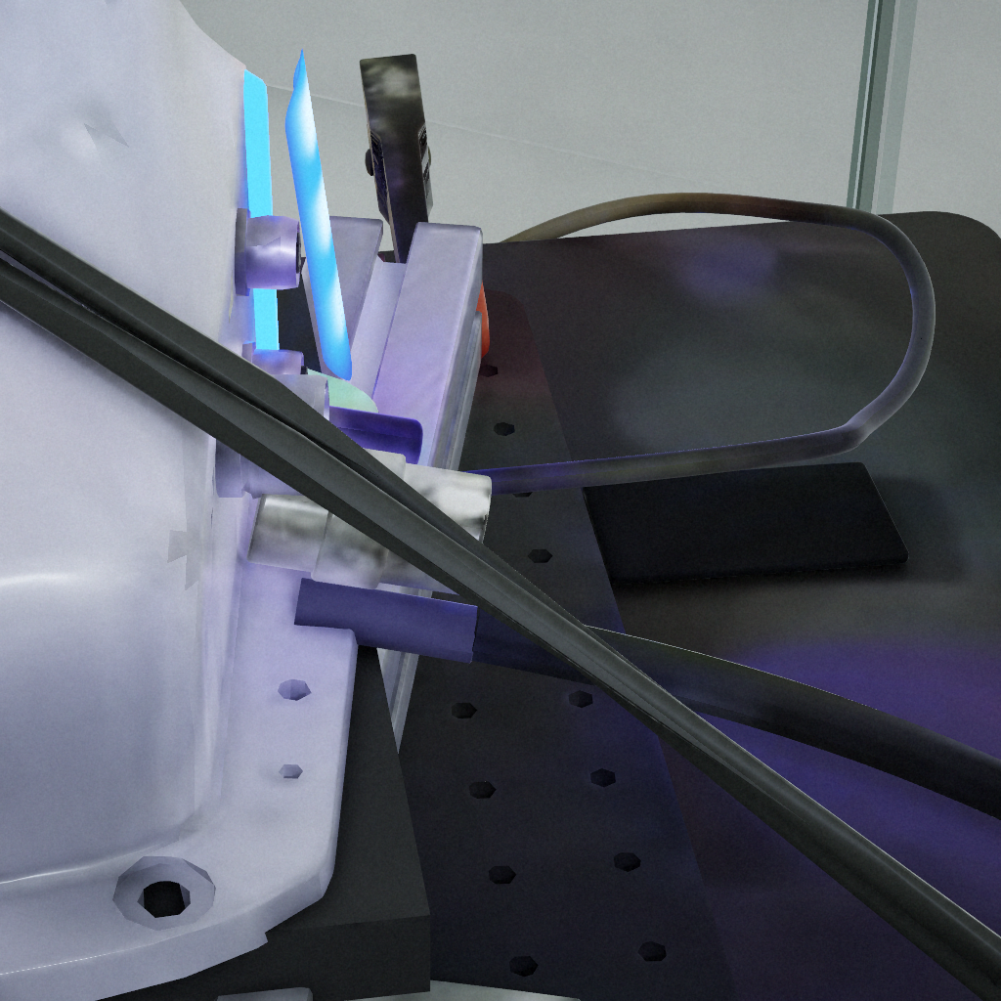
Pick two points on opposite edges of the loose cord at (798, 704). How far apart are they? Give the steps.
Actual span ≈ 1.1 cm
Endpoints: (787, 738), (806, 684)
Span in pixels = √((806 - 787)² + (738 - 684)²) = 57 px
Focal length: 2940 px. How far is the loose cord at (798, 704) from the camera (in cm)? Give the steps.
Depth = focal length × actual span / span in pixels = 2940 × 1.1 / 57 = 56.7 cm
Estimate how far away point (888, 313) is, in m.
0.78
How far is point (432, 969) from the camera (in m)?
0.56
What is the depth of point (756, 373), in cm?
75.4
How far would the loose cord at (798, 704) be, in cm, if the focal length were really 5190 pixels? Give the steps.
Depth = focal length × actual span / span in pixels = 5190 × 1.1 / 57 = 100.2 cm
